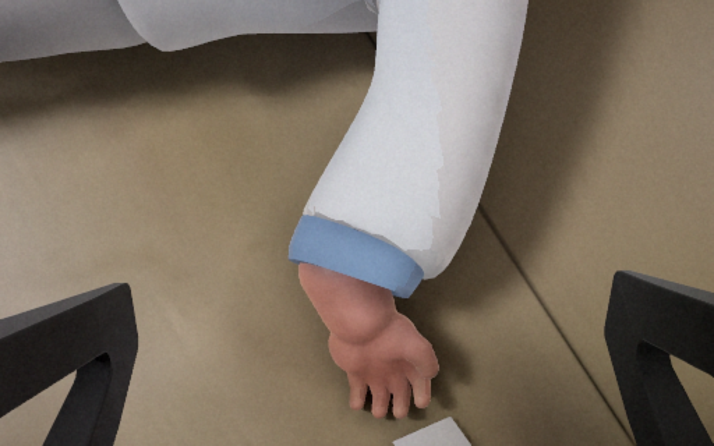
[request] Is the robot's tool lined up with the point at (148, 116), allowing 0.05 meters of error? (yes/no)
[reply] No
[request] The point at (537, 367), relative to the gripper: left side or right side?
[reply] right
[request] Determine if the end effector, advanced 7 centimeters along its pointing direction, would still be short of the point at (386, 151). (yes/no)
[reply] Yes
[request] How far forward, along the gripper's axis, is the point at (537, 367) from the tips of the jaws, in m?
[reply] 0.111
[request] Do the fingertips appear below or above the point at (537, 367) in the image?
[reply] Above
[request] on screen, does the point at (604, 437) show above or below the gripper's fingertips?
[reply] Below
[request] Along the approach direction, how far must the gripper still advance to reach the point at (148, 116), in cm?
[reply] 17.3
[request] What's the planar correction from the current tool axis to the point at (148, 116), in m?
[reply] left 0.089; down 0.016
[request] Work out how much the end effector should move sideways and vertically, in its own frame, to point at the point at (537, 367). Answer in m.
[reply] right 0.068; down 0.098
